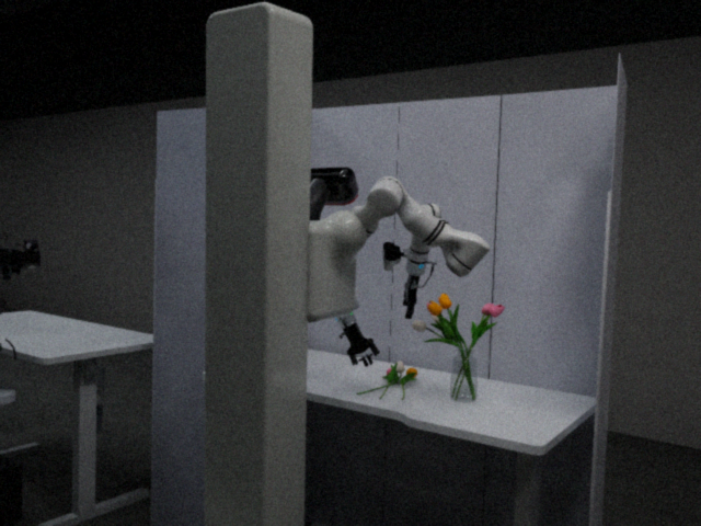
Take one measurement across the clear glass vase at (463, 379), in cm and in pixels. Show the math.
Actual size ~ 17.2 cm
Opposite edges: (463, 346), (463, 402)
Apparent size = 402 - 346 = 56 px
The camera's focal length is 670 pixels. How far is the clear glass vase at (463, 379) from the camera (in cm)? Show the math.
Depth = focal length * actual size / apparent size = 670 * 17.2 / 56 = 205.8 cm
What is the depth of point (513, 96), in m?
2.315
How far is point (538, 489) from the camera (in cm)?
200.0
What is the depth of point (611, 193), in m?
1.750
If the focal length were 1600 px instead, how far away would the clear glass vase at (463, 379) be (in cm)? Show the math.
Depth = focal length * actual size / apparent size = 1600 * 17.2 / 56 = 491.4 cm
